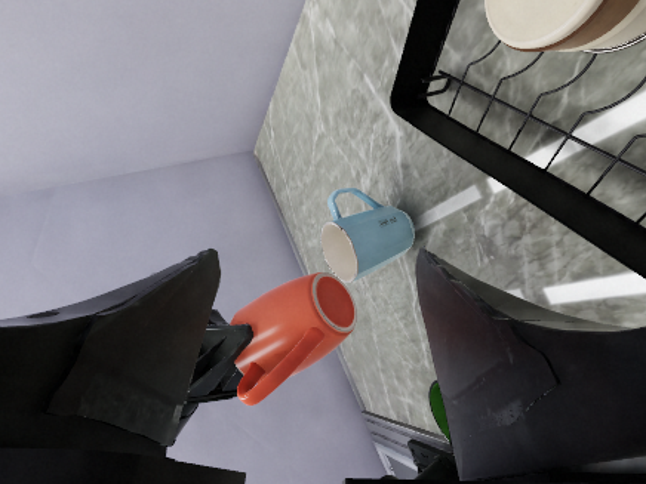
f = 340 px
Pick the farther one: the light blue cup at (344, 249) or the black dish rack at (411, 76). the light blue cup
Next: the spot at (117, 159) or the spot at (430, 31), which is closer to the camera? the spot at (430, 31)
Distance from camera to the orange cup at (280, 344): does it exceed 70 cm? nope
